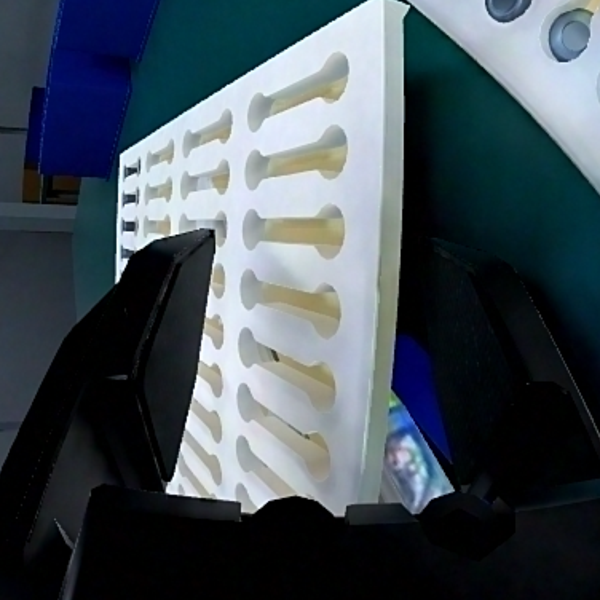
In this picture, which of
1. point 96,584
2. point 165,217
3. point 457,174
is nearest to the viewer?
point 96,584

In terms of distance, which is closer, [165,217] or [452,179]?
[452,179]

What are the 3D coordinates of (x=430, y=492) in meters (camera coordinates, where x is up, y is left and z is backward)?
(-0.043, -0.028, -0.101)

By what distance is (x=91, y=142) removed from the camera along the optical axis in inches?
16.62

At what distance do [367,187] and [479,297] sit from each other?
28 millimetres

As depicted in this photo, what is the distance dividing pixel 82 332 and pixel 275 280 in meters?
0.06

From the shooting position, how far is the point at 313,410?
0.10 m

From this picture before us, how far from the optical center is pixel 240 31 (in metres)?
0.20

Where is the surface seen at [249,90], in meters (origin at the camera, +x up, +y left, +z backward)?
(0.057, 0.014, -0.126)

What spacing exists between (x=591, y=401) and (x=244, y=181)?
10.0 centimetres

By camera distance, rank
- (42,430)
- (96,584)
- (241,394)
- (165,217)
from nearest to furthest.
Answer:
(96,584) < (42,430) < (241,394) < (165,217)

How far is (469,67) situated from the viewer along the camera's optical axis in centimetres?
9.6

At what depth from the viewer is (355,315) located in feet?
0.29

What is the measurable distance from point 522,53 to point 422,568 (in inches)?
3.43

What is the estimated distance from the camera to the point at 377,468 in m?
0.09

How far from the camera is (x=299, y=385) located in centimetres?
11.0

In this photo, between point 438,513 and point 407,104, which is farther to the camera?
point 407,104

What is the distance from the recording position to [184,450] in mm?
184

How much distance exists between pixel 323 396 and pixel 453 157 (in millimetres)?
60

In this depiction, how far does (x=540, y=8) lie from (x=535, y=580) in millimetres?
89

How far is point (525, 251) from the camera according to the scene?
0.293 feet

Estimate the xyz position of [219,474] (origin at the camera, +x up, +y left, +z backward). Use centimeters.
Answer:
(-6.0, 2.6, -16.0)

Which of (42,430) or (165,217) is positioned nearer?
(42,430)
